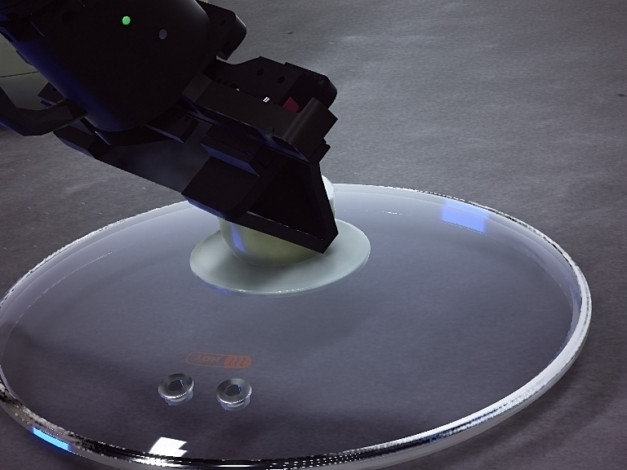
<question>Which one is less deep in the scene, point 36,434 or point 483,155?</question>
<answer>point 36,434</answer>
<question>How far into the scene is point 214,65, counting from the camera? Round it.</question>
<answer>66 centimeters</answer>
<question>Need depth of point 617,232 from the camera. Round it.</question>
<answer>83 centimeters</answer>
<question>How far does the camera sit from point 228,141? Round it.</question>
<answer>63 centimeters</answer>
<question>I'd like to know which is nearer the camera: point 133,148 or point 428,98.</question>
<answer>point 133,148</answer>
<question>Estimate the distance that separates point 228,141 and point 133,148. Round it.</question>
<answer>8 centimeters</answer>
